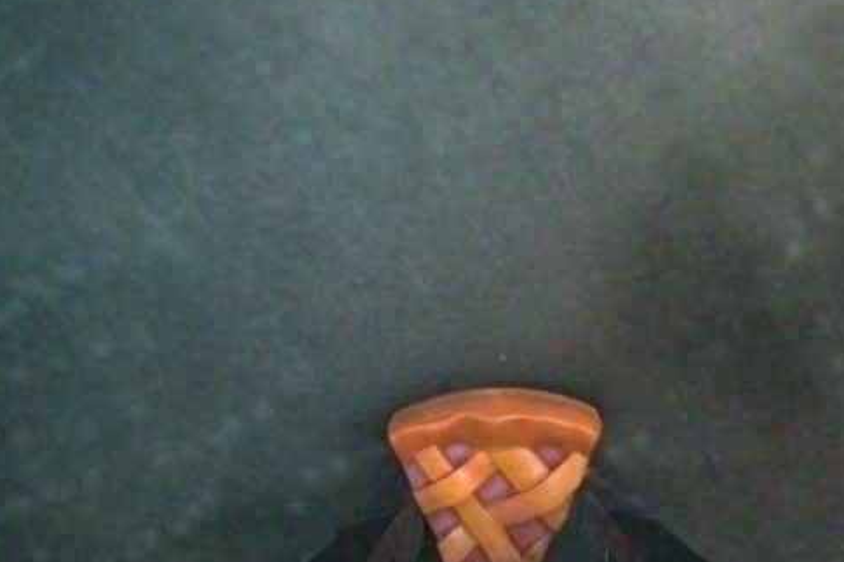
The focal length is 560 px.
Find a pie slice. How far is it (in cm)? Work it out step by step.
Position in the image: (498, 495)
Endpoints: (431, 529), (589, 456)
Size in the image = √((589 - 431)² + (529 - 456)²) = 174 px
Physical size ≈ 4.8 cm
Distance from the camera = focal length · physical size / size in the image = 560 · 4.8 / 174 = 15.4 cm
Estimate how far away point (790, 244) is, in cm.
17.0
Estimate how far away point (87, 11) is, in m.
0.16
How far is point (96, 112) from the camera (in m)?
0.17
